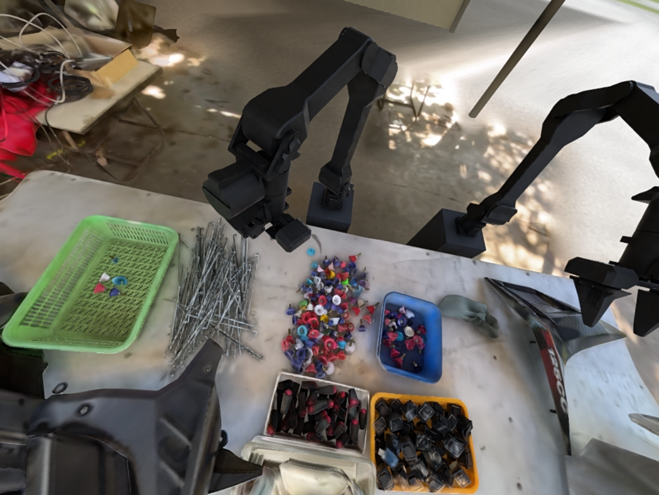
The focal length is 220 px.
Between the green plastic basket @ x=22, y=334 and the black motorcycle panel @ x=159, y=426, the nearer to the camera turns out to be the black motorcycle panel.
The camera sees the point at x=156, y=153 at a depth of 1112 millimeters.
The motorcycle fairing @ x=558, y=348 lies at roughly 561 millimeters from the camera.
